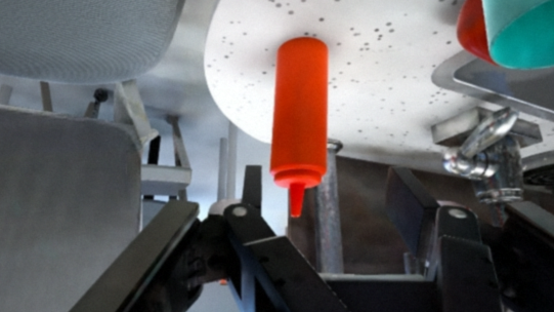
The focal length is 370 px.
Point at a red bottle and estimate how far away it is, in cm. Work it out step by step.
Location: (305, 107)
Edge pixels: (296, 216), (302, 37)
Apparent size = sqrt((302 - 296)**2 + (216 - 37)**2) = 179 px
Real size ~ 11.1 cm
Distance = focal length * real size / apparent size = 370 * 11.1 / 179 = 22.9 cm
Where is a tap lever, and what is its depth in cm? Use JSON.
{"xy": [454, 158], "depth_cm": 32.3}
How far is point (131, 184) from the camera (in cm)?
42.5
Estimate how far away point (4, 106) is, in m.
0.471
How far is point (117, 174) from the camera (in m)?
0.437
